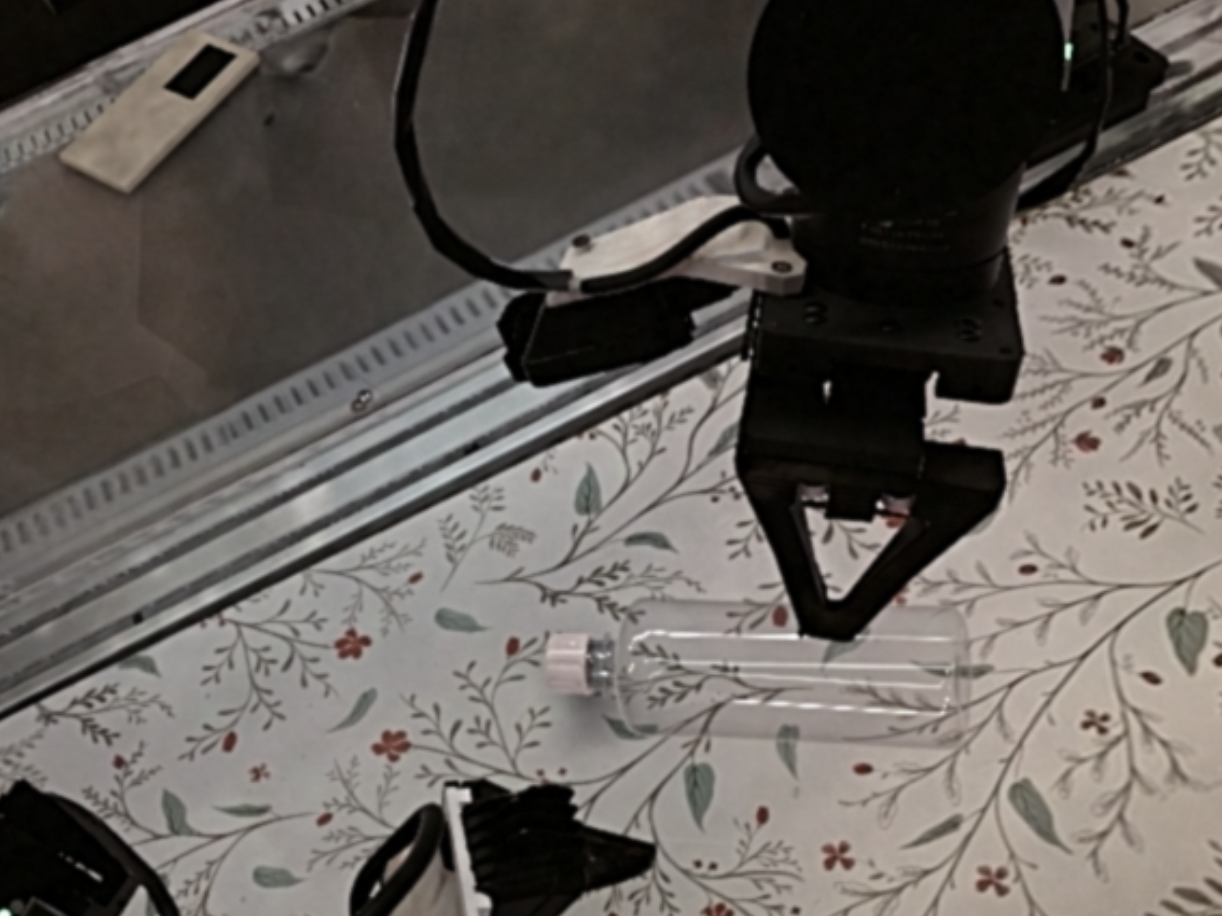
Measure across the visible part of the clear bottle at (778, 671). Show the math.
Physical size ≈ 16.5 cm
Edge pixels: (584, 664), (971, 679)
Size in pixels = √((971 − 584)² + (679 − 664)²) = 387 px
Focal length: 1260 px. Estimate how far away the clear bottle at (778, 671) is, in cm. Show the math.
Depth = focal length × physical size ÷ size in pixels = 1260 × 16.5 ÷ 387 = 53.7 cm
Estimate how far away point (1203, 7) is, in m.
0.77
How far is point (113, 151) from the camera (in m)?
0.92
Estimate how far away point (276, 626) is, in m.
0.68
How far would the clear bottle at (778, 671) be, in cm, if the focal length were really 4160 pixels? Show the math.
Depth = focal length × physical size ÷ size in pixels = 4160 × 16.5 ÷ 387 = 177.4 cm
